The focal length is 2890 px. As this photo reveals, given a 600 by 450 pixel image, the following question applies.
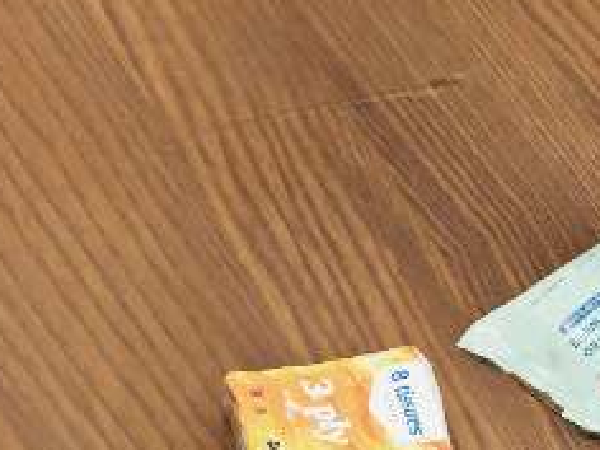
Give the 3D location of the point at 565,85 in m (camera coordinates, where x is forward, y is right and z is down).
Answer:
(1.198, 0.110, -0.058)

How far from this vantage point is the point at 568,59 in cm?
120.8

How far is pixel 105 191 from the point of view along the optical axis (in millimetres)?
1157

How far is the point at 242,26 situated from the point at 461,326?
0.601 ft

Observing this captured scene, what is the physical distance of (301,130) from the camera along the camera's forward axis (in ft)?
3.870

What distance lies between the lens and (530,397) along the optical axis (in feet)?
3.578

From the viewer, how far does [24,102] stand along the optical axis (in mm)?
1188

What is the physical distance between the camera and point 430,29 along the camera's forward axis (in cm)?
121.9

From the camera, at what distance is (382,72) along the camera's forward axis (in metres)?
1.202

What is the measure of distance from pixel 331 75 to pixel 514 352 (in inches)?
6.49

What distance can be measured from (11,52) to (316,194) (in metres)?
0.148

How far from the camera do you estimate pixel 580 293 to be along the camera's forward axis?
43.35 inches

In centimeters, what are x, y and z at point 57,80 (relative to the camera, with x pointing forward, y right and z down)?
(119.7, -10.0, -6.0)

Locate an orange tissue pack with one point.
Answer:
(275,433)
